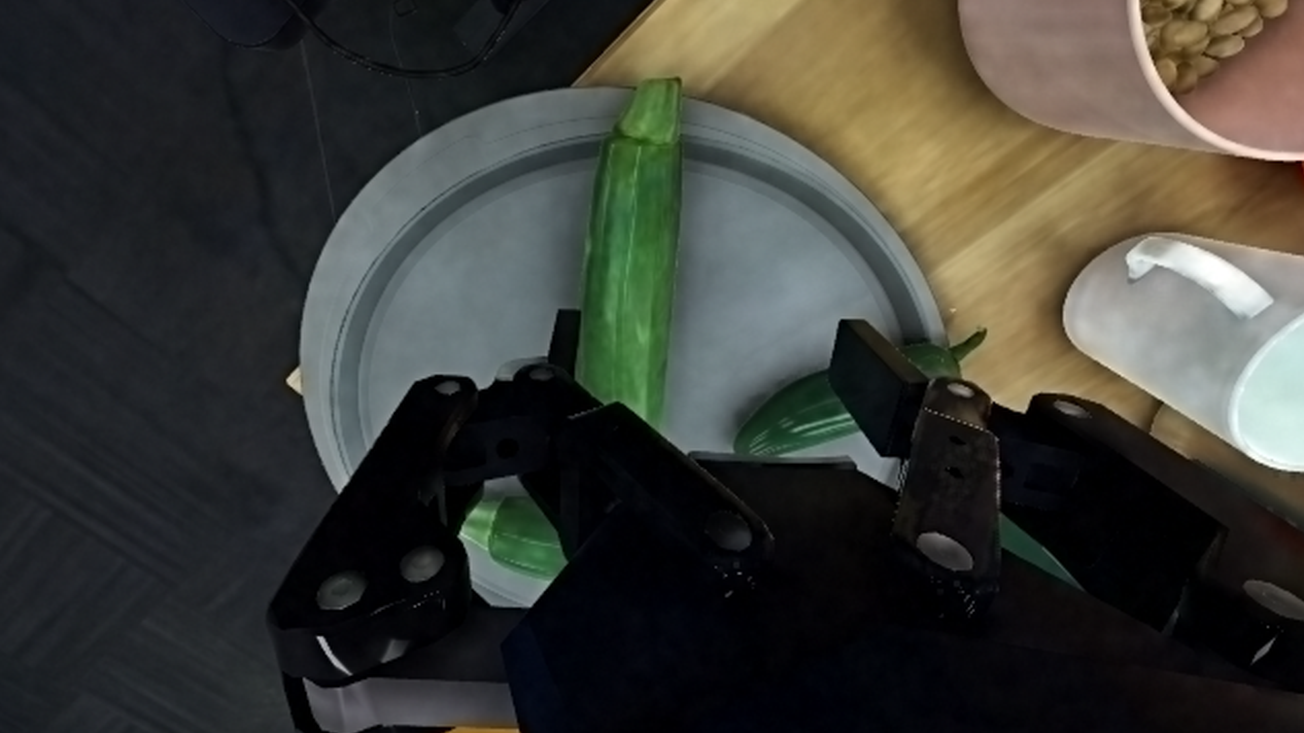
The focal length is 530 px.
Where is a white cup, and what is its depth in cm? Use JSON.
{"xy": [1274, 316], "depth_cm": 17.3}
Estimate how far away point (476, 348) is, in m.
0.27
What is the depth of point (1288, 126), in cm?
16.2
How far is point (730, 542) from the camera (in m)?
0.07
